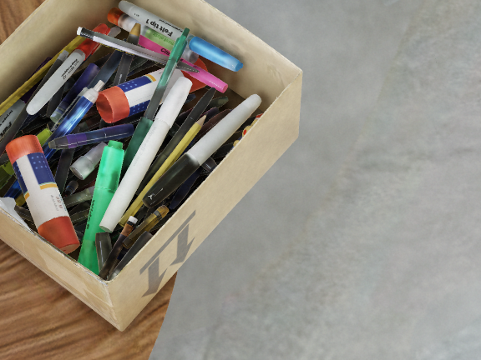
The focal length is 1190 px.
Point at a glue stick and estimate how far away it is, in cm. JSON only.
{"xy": [35, 179], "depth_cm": 93.2}
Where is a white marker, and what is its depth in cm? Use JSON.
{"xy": [144, 161], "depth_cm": 95.1}
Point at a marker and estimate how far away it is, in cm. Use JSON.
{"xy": [205, 147], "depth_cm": 95.8}
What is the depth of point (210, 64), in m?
1.029
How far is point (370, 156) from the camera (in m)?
1.540
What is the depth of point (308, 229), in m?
1.493
